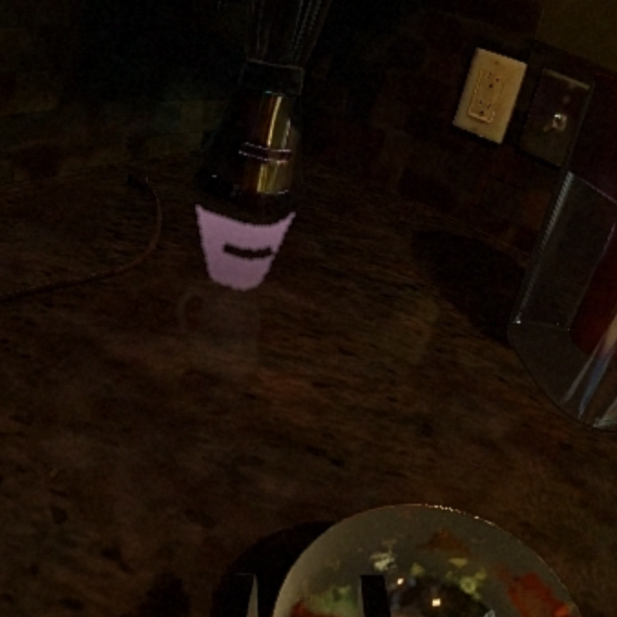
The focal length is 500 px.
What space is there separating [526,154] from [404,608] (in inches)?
23.51

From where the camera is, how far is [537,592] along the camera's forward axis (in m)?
0.172

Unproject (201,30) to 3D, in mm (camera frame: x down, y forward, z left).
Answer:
(-384, 613, 147)

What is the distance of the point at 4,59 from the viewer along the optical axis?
42.4 centimetres

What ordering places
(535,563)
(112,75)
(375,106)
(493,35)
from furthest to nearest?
(375,106)
(493,35)
(112,75)
(535,563)

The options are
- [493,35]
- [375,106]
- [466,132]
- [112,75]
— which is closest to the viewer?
[112,75]

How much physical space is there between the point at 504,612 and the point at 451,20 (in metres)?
0.696

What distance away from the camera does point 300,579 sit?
0.168 meters

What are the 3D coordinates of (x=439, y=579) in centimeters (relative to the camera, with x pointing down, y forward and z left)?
(12.1, 19.8, -5.8)

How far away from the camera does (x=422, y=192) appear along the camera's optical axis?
728 millimetres

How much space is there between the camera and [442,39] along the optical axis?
0.627 m

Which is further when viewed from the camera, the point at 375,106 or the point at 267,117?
the point at 375,106

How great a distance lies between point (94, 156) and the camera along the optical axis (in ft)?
1.923

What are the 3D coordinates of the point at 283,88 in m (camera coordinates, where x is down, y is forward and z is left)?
(-0.253, 0.542, 0.028)

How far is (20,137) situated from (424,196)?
555 millimetres

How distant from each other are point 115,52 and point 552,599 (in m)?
0.658

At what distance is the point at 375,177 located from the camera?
0.768 m

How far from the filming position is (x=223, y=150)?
1.867ft

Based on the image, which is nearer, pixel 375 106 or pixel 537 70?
pixel 537 70

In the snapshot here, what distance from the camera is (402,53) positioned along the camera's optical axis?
0.671 m

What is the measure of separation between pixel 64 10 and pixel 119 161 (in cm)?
22.3

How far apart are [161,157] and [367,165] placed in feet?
1.035
